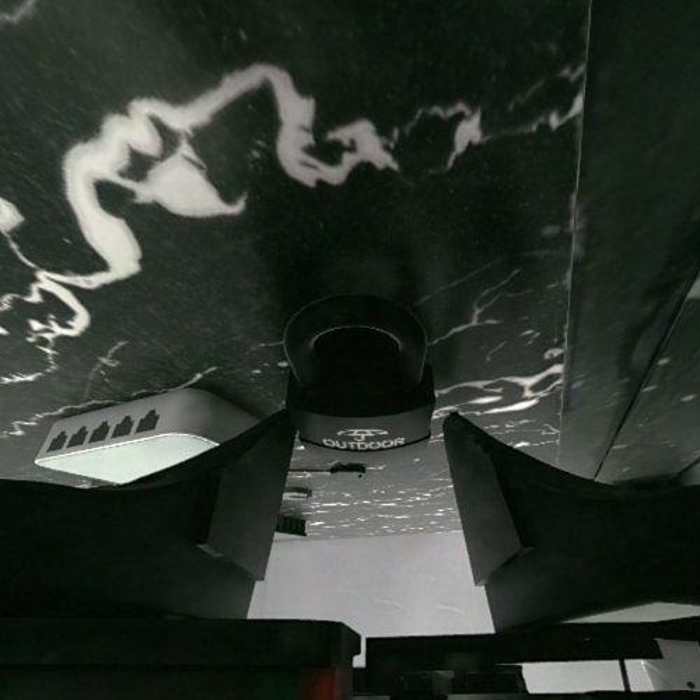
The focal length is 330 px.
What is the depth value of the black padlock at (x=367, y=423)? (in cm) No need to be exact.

11 centimetres

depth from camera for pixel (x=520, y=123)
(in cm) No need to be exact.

6 centimetres

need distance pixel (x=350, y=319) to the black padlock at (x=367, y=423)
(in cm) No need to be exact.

4 centimetres

